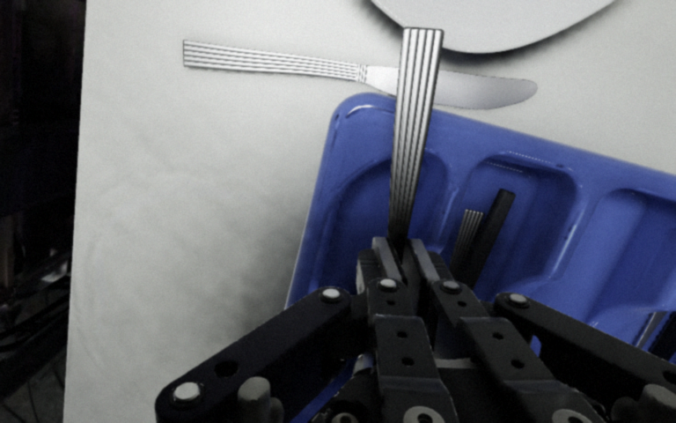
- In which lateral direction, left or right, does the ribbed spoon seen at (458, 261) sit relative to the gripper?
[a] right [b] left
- [a]
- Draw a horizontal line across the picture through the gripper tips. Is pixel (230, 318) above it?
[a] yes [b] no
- [b]
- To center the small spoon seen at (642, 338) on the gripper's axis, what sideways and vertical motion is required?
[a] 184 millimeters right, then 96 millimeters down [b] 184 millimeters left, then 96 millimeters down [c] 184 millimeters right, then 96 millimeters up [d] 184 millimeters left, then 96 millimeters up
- [a]
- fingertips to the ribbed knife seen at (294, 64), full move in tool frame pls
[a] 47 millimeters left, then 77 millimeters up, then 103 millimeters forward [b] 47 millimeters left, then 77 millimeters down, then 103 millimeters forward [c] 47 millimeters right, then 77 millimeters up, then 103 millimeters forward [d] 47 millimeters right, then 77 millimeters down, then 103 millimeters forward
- [a]
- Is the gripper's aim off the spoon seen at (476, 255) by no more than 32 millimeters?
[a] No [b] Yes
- [a]
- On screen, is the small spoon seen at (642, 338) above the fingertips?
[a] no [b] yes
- [a]
